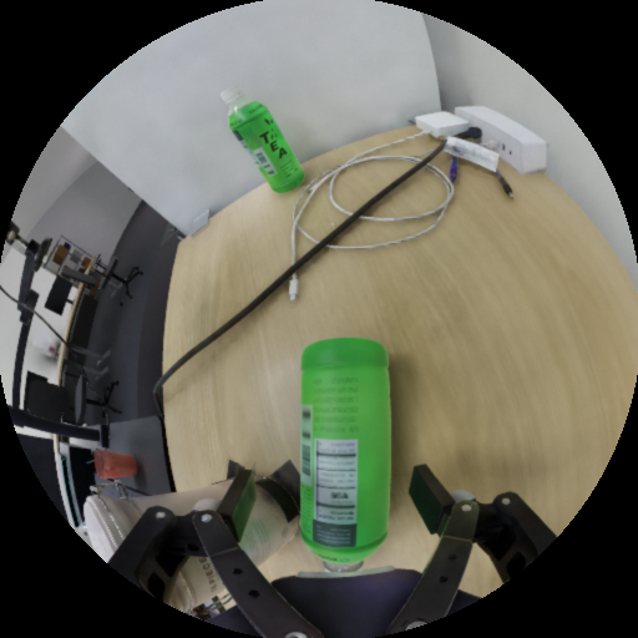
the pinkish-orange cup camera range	25 cm
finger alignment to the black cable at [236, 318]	10 cm to the left; 10 cm up
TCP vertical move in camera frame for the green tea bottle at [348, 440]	up
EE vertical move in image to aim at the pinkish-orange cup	down
